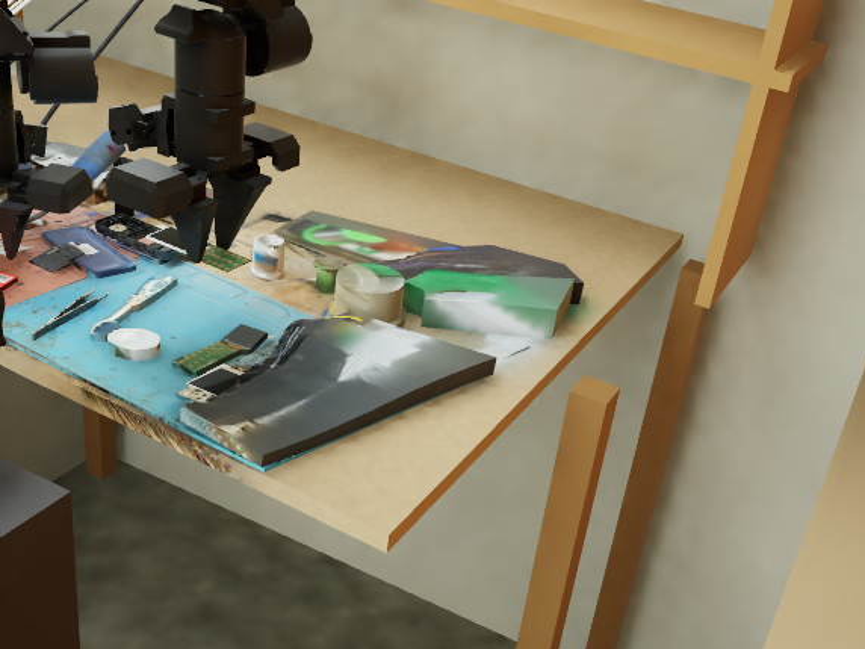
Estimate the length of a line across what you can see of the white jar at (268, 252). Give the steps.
True span ≈ 4.9 cm
Opposite edges: (268, 234), (268, 281)
Span in pixels = 281 - 234 = 47 px
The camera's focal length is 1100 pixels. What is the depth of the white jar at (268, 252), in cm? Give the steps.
Depth = focal length * true span / span in pixels = 1100 * 4.9 / 47 = 114.7 cm
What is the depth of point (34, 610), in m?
0.838
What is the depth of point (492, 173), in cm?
155.0
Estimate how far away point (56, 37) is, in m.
1.020
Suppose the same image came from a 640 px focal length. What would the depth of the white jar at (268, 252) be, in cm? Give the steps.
Depth = focal length * true span / span in pixels = 640 * 4.9 / 47 = 66.7 cm
